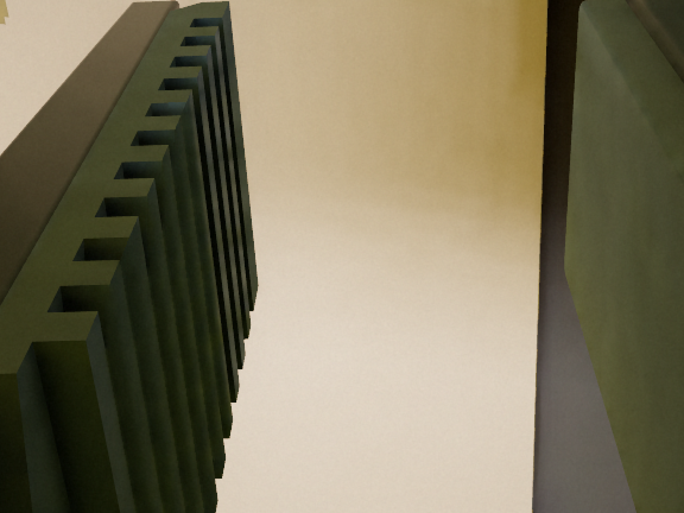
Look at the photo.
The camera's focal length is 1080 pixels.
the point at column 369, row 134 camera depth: 148 mm
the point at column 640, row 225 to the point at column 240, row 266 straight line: 31 mm
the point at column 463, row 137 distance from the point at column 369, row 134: 14 mm
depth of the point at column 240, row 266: 80 mm
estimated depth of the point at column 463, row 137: 142 mm
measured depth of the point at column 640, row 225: 60 mm
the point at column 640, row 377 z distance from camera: 61 mm
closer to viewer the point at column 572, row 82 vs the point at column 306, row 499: The point at column 572, row 82
